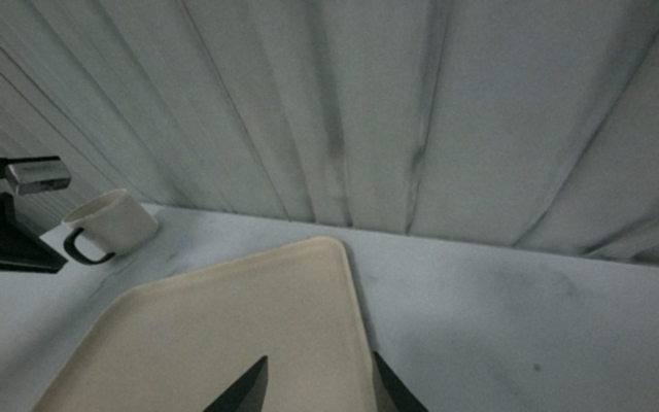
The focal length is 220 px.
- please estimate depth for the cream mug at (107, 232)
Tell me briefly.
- Maybe 14 inches.
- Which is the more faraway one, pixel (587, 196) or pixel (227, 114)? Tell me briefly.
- Looks like pixel (227, 114).
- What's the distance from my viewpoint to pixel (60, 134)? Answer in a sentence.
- I'd estimate 19 inches.
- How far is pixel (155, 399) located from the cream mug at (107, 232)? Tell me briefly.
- Best guess: 12 inches.
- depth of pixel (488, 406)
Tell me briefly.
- Somewhere near 5 inches.
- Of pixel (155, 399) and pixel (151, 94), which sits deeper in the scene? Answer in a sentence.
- I'd go with pixel (151, 94).
